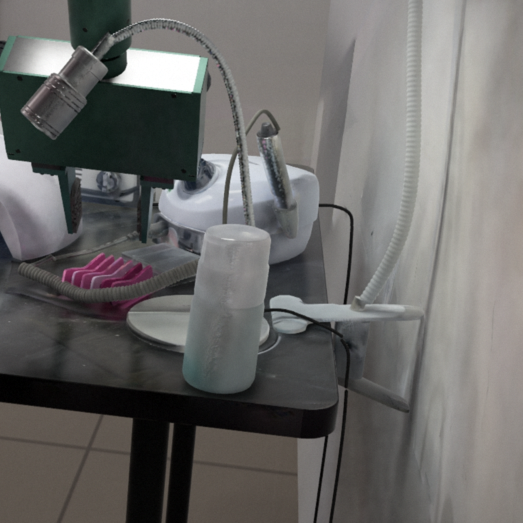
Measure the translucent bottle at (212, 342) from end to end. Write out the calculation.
Physical span ≈ 4.6 cm
Edge pixels: (186, 339), (258, 349)
Span in pixels = sqrt((258 - 186)^2 + (349 - 339)^2) = 73 px
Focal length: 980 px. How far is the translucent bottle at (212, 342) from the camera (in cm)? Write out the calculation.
Distance from the camera = focal length * physical span / span in pixels = 980 * 4.6 / 73 = 61.8 cm
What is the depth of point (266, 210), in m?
0.839
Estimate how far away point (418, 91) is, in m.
0.707
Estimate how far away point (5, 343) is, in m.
0.663
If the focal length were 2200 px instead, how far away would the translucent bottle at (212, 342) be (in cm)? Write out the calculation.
Distance from the camera = focal length * physical span / span in pixels = 2200 * 4.6 / 73 = 138.6 cm
